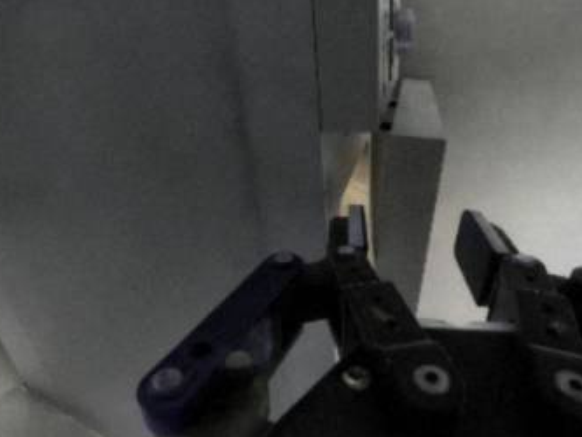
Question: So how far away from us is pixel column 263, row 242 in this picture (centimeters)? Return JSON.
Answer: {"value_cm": 22.4}

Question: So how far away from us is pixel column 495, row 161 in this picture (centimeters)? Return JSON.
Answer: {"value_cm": 40.5}

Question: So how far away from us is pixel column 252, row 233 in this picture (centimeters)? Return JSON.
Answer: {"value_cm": 22.2}

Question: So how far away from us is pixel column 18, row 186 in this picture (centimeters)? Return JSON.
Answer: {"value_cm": 25.3}

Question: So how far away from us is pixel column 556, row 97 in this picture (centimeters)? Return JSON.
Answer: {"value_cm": 36.6}

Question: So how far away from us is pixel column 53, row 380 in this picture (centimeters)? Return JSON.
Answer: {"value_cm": 33.5}

